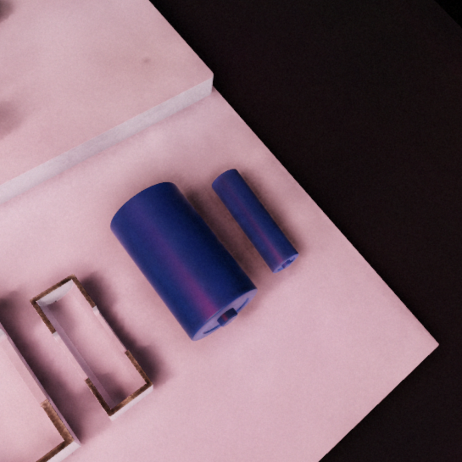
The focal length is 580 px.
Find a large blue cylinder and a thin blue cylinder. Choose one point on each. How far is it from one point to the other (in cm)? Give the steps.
Large blue cylinder: pixel (184, 271), depth ≈ 21.9 cm
Thin blue cylinder: pixel (268, 245), depth ≈ 25.1 cm
Gap across the image ≈ 3.1 cm
Depth gap = 25.1 - 21.9 = 3.2 cm
Distance = √(gap across the image² + depth gap²) = √(3.1² + 3.2²) = 4.5 cm
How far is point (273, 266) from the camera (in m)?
0.251
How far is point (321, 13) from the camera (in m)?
0.349
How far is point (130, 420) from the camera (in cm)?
22.1
